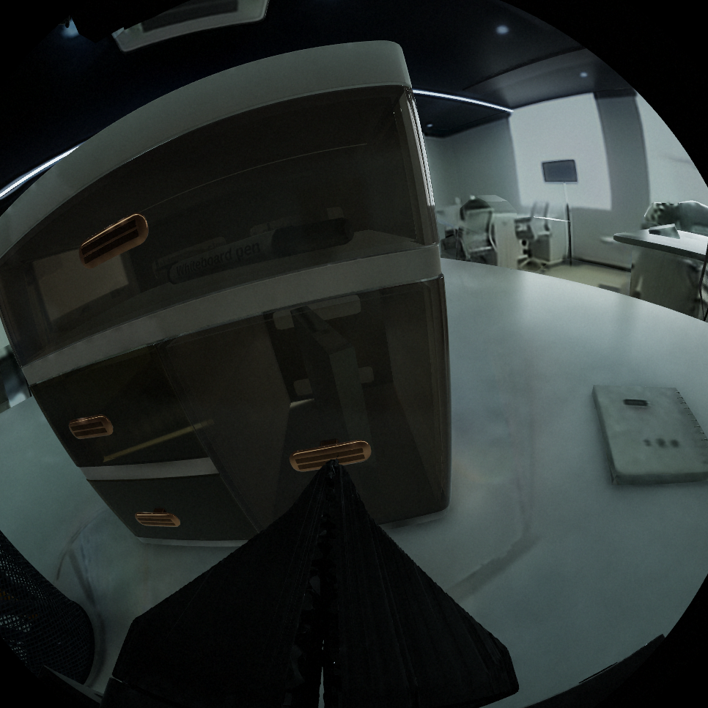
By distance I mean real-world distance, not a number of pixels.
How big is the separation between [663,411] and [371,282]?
9.93 inches

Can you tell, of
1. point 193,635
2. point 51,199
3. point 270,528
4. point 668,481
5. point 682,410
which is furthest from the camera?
point 682,410

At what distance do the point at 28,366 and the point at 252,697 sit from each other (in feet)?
0.596

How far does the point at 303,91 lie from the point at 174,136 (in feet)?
0.144

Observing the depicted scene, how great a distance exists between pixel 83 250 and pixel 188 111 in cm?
5.8

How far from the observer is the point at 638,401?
0.570 feet

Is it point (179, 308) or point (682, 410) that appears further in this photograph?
point (682, 410)

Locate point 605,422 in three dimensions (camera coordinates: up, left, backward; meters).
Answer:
(-0.048, -0.182, -0.169)

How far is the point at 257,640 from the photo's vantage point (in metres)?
0.022

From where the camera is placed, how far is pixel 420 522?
0.507 feet

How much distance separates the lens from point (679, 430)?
132 millimetres

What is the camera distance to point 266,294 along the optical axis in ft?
0.321

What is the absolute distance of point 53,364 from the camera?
9.9 centimetres

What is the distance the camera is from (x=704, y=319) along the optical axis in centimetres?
26.8

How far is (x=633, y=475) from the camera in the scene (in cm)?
12.3

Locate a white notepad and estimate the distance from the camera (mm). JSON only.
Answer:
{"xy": [670, 443], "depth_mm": 127}

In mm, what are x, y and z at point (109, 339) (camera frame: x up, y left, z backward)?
(6, 99, -98)

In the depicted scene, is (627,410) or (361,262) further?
(627,410)
